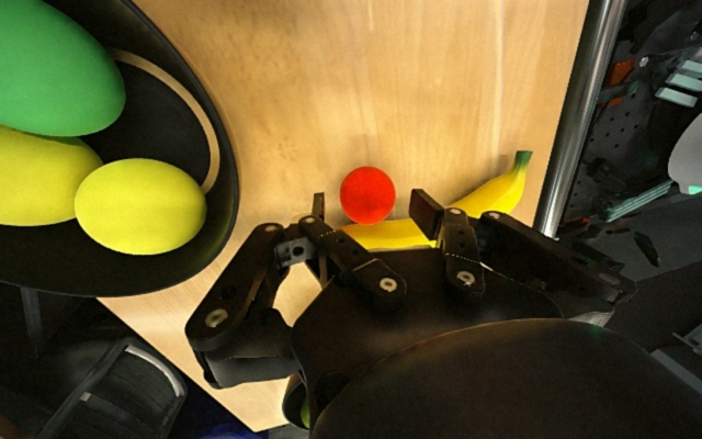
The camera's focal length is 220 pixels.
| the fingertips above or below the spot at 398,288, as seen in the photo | above |
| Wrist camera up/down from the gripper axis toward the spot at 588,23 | up |
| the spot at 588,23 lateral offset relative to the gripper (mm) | 200 to the right |
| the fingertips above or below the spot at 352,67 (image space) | below |
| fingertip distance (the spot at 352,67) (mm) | 92 |
